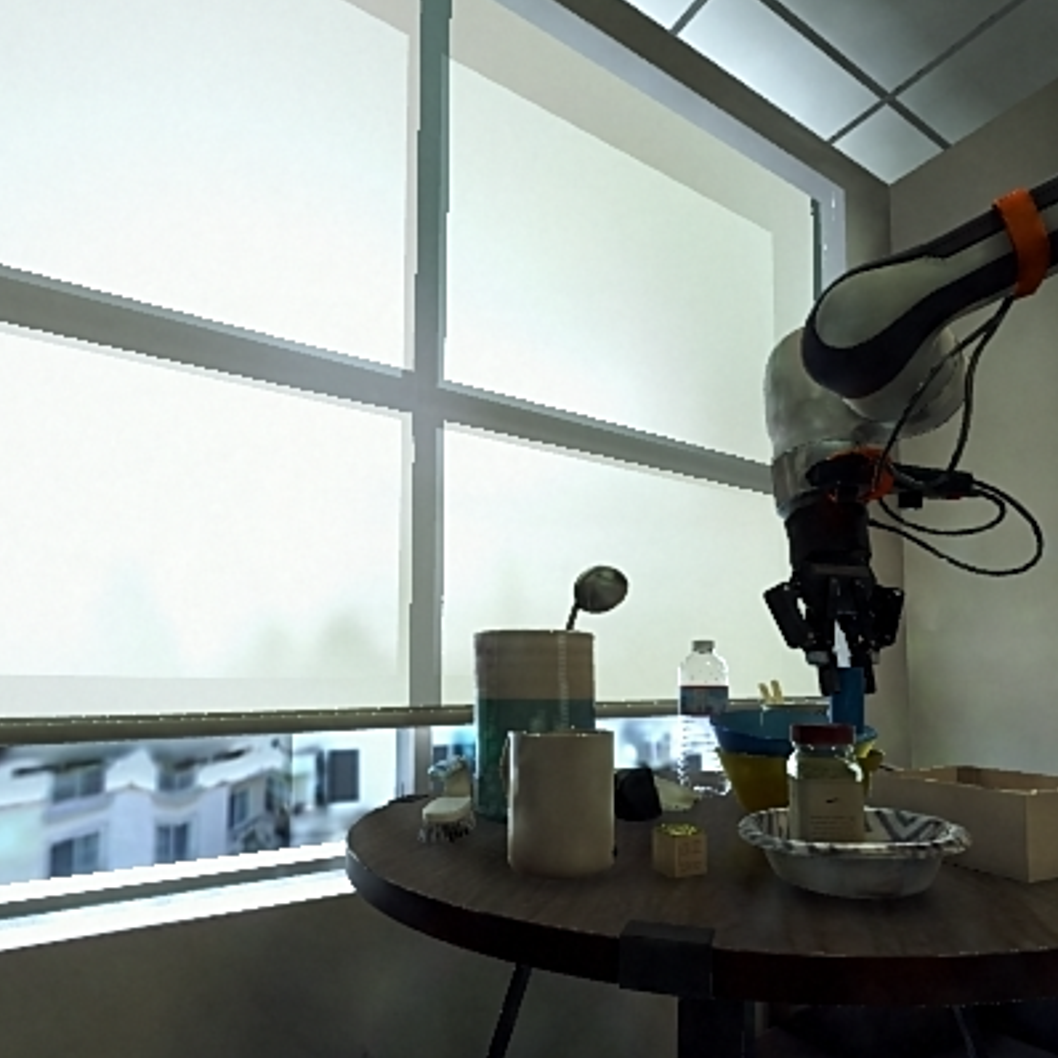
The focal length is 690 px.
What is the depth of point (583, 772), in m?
0.486
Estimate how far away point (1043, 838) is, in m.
0.491
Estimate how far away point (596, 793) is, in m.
0.491
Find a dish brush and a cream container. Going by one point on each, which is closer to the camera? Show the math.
Dish brush: pixel (461, 812), depth: about 62.2 cm
Cream container: pixel (548, 812), depth: about 48.2 cm
Depths: 48.2 < 62.2
Closer: cream container
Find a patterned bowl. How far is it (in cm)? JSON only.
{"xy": [886, 854], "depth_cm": 41.3}
